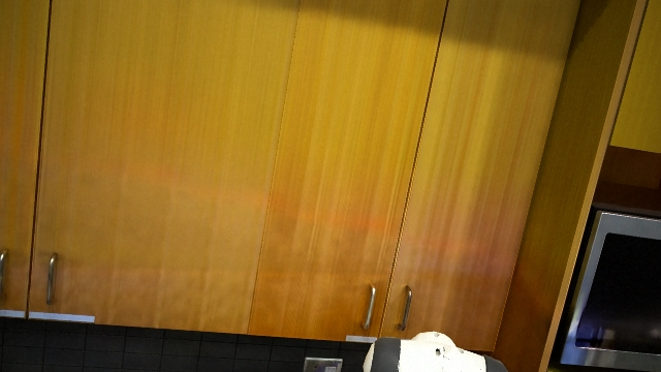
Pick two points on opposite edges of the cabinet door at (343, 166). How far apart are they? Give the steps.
Actual size ≈ 30.2 cm
Edges: (275, 156), (410, 177)
Apparent size = √((410 - 275)² + (177 - 156)²) = 137 px
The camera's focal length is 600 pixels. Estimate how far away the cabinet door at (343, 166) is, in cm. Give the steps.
Depth = focal length × actual size / apparent size = 600 × 30.2 / 137 = 132.3 cm
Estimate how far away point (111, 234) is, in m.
1.220
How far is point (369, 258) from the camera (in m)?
1.342
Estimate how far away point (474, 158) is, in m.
1.337
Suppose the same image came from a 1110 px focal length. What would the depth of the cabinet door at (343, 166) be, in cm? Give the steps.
Depth = focal length × actual size / apparent size = 1110 × 30.2 / 137 = 244.7 cm
